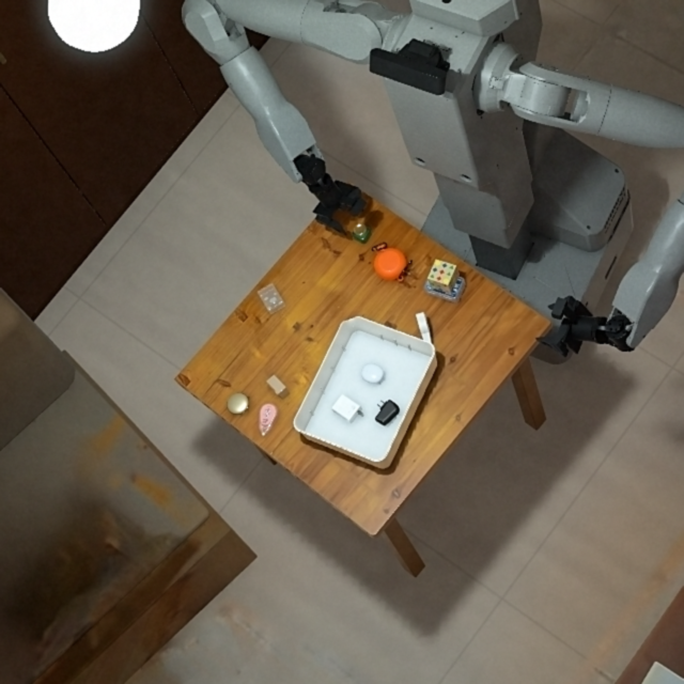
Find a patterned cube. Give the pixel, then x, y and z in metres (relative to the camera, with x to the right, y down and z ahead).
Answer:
[449,276], at (0.260, -0.159, 4.115)

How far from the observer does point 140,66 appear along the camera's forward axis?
4.88 meters

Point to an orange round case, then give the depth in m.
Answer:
[387,259], 4.217 m

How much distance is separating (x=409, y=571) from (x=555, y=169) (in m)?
1.14

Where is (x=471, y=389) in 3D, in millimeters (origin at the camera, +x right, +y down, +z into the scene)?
(312, 114, 4086)

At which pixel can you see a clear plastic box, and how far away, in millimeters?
[269,299], 4254 millimeters

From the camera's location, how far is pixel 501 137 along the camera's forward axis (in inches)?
155.84

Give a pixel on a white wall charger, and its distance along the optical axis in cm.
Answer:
(342, 407), 410.0 cm

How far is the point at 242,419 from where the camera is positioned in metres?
4.18

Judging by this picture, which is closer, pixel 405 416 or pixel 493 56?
pixel 493 56

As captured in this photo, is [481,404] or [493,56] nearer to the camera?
[493,56]

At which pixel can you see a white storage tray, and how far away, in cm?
(409,354), 414.8 cm

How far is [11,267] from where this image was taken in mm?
4900

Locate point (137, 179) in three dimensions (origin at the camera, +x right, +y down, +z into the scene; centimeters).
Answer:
(-62.3, -49.6, 518.2)

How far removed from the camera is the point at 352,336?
419.6 cm

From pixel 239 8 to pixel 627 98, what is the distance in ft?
3.02

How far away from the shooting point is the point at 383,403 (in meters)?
4.11

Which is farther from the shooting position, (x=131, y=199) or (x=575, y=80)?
(x=131, y=199)

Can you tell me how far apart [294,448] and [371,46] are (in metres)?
0.99

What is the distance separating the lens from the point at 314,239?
4323 mm

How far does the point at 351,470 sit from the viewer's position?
4071mm

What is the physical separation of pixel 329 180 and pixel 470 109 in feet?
1.78

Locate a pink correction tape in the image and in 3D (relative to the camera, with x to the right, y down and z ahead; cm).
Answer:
[268, 419], at (-17.8, 18.9, 414.5)
